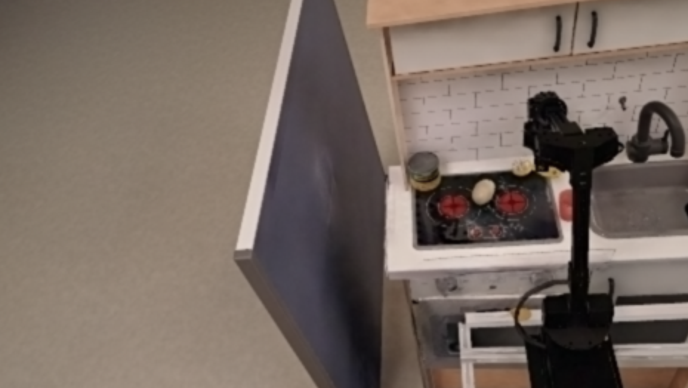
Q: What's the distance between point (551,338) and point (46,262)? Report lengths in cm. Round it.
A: Straight line: 199 centimeters.
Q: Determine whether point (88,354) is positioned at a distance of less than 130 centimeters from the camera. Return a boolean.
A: False
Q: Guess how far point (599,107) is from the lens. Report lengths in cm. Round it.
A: About 118 centimeters from the camera.
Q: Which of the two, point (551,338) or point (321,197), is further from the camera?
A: Point (321,197) is the more distant one.
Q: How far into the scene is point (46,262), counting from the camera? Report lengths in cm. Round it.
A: It's about 228 centimeters away.
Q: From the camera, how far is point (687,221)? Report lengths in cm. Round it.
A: Point (687,221) sits about 119 centimeters away.
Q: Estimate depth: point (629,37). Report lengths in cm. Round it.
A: The camera is 99 centimeters from point (629,37).
